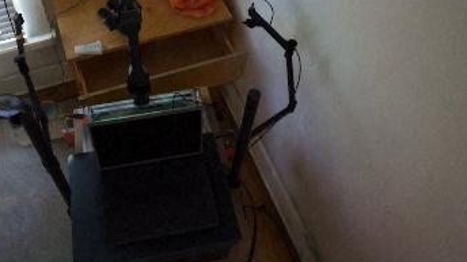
Let's figure out how wide the laptop is. In m, please.
0.35 meters
Which is closer: the white remote @ column 82, row 49, the laptop?
the laptop
How much is the distance from the white remote @ column 82, row 49 to the laptop @ column 160, row 185 in m?
0.81 meters
